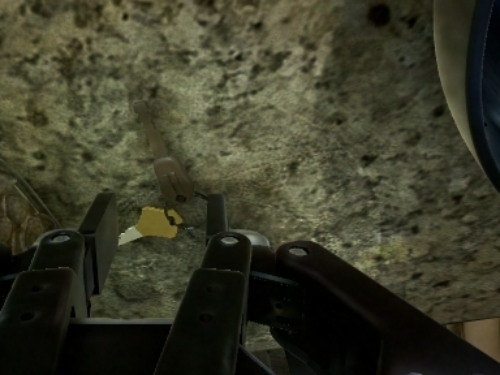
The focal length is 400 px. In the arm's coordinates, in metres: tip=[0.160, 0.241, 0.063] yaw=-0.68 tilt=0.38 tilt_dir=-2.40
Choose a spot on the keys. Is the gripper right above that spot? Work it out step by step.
Keys: at (168, 180)
Spot straight below the gripper: (173, 148)
Offset right in the image ≈ -0.001 m
Offset up in the image ≈ -0.013 m
Image right, in the arm's axes = (cos(yaw), sin(yaw)) = (cos(-0.68), sin(-0.68)) = (0.778, -0.629)
Image up, in the arm's axes = (-sin(yaw), cos(yaw)) = (0.629, 0.778)
Move = offset right * image right + offset up * image up = -0.001 * (0.778, -0.629) + (-0.013) * (0.629, 0.778) = (-0.009, -0.009) m
New position = tip + move = (0.160, 0.241) + (-0.009, -0.009) = (0.151, 0.232) m
Distance to move = sqrt((-0.009)^2 + (-0.009)^2) = 0.013 m
Lined up (within 0.02 m)? 0.013 < 0.02, so yes
